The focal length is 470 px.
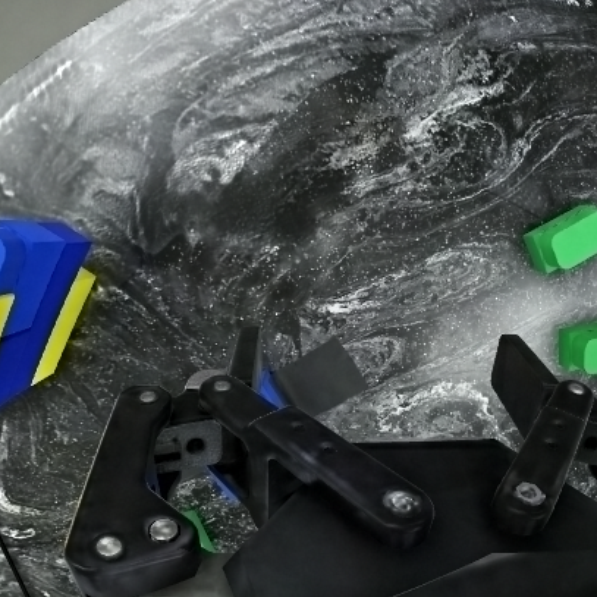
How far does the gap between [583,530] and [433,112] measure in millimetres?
315

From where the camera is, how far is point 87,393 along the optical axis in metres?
0.35

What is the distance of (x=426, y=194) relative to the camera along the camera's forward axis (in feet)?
1.08

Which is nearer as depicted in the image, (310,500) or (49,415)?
(310,500)

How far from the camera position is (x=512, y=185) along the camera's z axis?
32.8 centimetres

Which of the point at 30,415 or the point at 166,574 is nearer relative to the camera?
the point at 166,574

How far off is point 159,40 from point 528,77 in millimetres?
292

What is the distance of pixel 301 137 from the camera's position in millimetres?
327

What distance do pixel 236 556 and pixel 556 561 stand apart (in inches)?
2.05

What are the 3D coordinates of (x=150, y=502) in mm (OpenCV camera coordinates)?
(-27, 37, 76)

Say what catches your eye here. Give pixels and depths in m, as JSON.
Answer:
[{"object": "green block", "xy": [583, 241], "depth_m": 0.294}, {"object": "blue building block", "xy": [33, 257], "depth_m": 0.231}, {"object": "yellow block", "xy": [85, 279], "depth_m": 0.324}]

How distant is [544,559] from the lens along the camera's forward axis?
0.128ft

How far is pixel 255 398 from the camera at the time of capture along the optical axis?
10.9 cm

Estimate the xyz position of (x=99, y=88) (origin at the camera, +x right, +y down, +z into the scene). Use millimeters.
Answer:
(-155, -171, 323)

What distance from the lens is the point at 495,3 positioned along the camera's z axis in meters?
0.31

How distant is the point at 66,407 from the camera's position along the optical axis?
1.173 ft

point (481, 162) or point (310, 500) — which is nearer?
point (310, 500)

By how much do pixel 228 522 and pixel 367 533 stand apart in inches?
13.43
